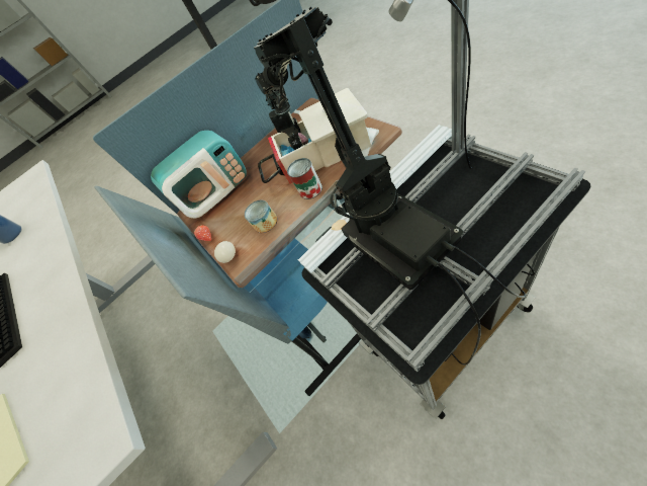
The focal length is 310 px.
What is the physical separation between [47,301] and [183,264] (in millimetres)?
439

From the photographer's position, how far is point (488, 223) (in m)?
0.64

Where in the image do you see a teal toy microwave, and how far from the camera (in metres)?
[187,187], 0.831 metres

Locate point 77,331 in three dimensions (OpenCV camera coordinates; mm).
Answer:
(-572, 206, 724)

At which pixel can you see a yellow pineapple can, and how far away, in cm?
(258, 213), 75.4 cm

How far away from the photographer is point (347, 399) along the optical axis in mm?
1128

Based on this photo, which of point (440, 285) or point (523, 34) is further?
point (523, 34)

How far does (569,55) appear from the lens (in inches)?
66.92

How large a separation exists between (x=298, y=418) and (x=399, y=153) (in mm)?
1373

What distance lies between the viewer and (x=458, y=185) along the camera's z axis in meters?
0.71

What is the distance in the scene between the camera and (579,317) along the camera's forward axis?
103.2 centimetres

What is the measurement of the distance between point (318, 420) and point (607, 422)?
86.0 cm

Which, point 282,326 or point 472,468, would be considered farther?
point 472,468

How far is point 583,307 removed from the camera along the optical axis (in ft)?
3.42

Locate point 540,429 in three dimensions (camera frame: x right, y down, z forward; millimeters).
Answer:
(636, 547, 913)

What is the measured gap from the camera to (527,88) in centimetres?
166.8

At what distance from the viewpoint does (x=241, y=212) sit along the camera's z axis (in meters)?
0.86

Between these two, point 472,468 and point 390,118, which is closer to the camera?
point 472,468

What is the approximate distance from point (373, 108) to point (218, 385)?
1.79 m
